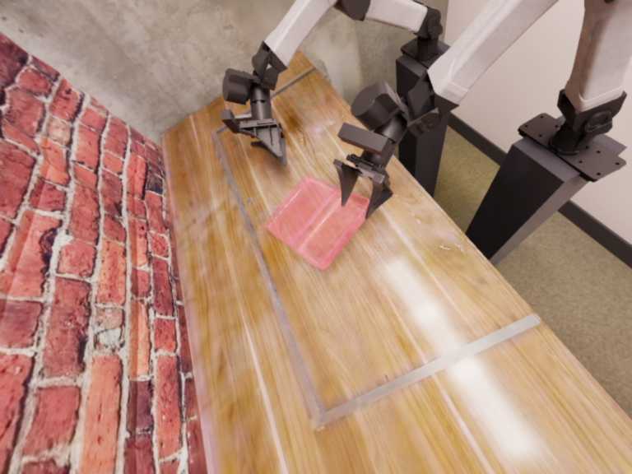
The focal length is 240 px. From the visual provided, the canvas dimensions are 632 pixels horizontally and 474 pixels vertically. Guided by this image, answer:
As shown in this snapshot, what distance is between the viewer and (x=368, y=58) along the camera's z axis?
4.108 feet

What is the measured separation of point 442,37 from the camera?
1.324m

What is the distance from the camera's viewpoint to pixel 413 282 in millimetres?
538

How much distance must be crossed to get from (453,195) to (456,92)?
1.244m

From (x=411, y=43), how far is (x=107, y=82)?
112.4 centimetres

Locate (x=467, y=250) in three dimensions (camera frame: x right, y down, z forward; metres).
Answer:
(0.329, 0.029, 0.529)

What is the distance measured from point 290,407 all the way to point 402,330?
289 mm

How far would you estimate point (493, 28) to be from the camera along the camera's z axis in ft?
1.061

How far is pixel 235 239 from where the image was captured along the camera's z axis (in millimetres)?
747

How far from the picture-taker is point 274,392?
54.0 cm

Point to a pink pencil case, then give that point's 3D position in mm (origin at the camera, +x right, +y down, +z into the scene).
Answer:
[301,221], at (-40, -43, 687)

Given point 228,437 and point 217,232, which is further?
point 217,232

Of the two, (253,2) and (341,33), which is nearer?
(253,2)

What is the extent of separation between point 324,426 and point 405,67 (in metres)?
1.037

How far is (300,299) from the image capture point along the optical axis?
605 mm

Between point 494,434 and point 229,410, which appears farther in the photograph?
point 229,410

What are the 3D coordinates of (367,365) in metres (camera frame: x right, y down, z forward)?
(0.106, 0.265, 0.503)

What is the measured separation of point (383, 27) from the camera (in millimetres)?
1165
